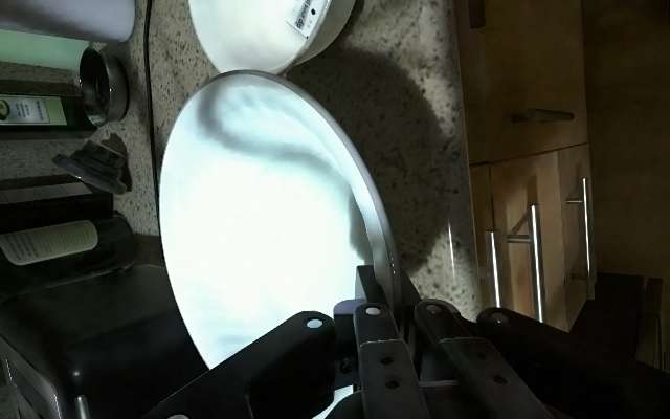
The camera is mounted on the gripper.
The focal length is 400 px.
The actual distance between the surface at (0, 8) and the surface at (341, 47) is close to fourteen inches.
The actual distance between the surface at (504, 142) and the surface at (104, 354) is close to seventeen inches.
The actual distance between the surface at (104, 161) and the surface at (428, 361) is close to twenty-one inches.
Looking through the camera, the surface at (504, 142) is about seventeen inches away.
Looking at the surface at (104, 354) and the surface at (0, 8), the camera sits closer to the surface at (104, 354).
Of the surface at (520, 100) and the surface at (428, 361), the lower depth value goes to the surface at (428, 361).
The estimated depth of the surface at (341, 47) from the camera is twelve inches.
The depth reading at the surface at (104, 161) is twenty-one inches.
